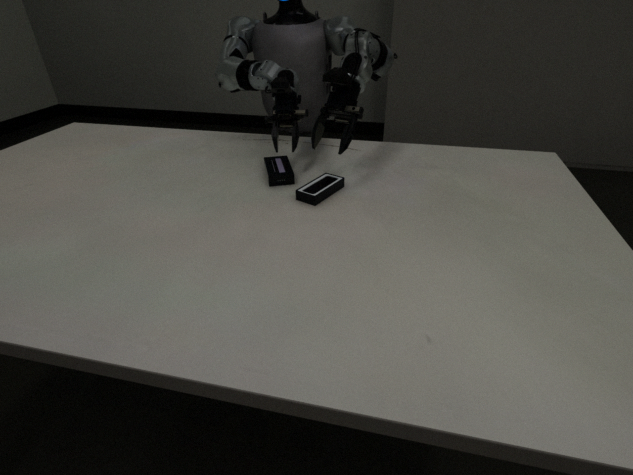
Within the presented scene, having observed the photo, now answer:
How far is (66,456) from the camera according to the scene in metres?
1.126

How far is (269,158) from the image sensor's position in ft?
2.908

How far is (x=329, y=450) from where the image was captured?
1.132 m

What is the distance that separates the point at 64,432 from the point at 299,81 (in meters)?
1.251

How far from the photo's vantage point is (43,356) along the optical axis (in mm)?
455

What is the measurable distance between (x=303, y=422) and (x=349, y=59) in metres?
1.024

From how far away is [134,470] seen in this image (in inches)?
42.94

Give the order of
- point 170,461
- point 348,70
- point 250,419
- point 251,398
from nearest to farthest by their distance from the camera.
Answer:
point 251,398 < point 348,70 < point 170,461 < point 250,419

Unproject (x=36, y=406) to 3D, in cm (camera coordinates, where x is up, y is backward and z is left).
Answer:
(-54.6, -126.3, 90.5)

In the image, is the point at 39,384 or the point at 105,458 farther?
the point at 39,384

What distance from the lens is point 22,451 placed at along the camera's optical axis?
1138 millimetres

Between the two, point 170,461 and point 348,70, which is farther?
point 170,461

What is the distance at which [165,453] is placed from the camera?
3.705 ft

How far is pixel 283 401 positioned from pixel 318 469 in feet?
2.767

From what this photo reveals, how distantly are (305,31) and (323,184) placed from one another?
0.490 m

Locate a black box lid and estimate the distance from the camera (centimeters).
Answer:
(275,171), 82.1 centimeters

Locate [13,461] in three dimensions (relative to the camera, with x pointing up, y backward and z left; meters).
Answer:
(-0.639, -1.115, 0.865)

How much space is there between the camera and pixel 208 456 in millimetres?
1121
